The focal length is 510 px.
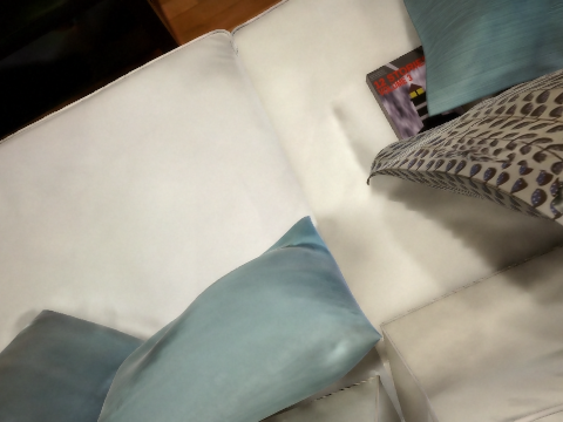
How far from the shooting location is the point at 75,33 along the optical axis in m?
1.482

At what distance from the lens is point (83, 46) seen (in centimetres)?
146.4

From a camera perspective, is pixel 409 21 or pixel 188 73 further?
pixel 188 73

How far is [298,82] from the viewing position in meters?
0.902

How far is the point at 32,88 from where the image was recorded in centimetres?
146.5

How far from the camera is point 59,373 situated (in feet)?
2.252

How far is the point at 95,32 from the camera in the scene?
4.817 ft

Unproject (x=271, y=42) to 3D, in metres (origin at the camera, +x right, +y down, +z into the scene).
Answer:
(-0.018, -0.308, 0.939)

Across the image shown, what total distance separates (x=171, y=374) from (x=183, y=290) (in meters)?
0.332

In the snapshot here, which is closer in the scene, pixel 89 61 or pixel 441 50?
pixel 441 50

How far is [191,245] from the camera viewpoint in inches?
34.06

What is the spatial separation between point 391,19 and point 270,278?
546mm

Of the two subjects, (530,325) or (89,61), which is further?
(89,61)

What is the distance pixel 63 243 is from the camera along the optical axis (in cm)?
90.5

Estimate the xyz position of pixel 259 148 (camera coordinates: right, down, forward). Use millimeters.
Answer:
(-38, -110, 896)

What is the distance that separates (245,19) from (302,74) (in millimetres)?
727

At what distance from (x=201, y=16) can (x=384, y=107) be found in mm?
948
